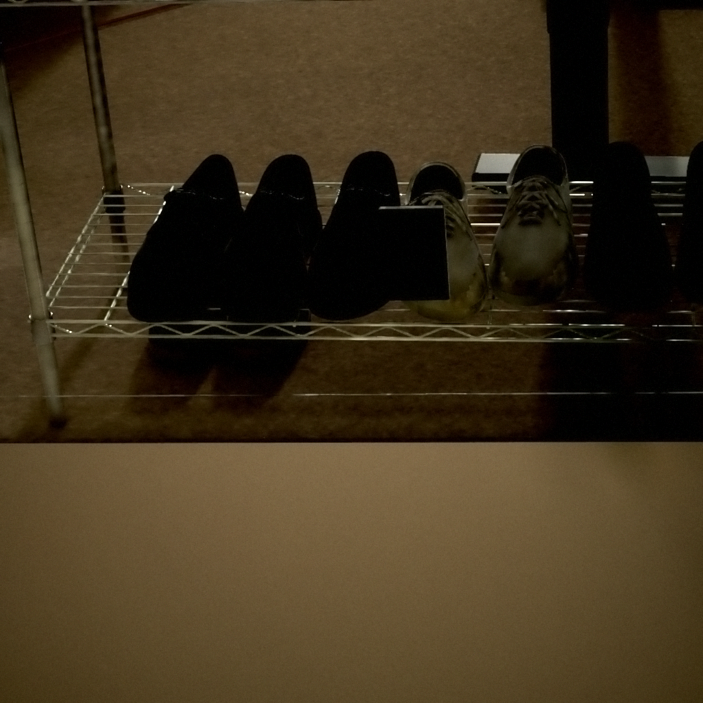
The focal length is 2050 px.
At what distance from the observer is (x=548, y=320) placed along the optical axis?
2758mm

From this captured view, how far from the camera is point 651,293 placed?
242.3 cm

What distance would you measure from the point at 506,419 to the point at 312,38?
1.41 m

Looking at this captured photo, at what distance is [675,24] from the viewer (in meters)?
3.68

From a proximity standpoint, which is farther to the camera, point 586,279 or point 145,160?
point 145,160

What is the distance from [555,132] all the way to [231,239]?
67.5 centimetres

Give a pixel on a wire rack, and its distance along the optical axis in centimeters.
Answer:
[29,252], 250.3 centimeters

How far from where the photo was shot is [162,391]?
2.67m

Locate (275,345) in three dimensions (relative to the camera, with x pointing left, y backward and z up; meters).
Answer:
(0.100, -2.707, 0.008)

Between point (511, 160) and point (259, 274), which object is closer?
point (259, 274)

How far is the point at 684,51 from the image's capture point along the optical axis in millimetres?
3565

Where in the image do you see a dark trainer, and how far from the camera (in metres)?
(270, 288), 2.466 metres

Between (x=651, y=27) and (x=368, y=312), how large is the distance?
1.41 m

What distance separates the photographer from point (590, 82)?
2.97 metres

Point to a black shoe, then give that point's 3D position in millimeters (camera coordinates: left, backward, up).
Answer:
(624,206), at (-332, -2492, 176)

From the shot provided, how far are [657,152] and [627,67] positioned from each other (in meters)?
0.36

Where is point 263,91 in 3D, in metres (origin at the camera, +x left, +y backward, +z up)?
(0.153, -3.556, 0.451)

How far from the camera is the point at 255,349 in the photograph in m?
2.70

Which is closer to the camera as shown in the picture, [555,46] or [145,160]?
[555,46]

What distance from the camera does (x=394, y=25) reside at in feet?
12.44
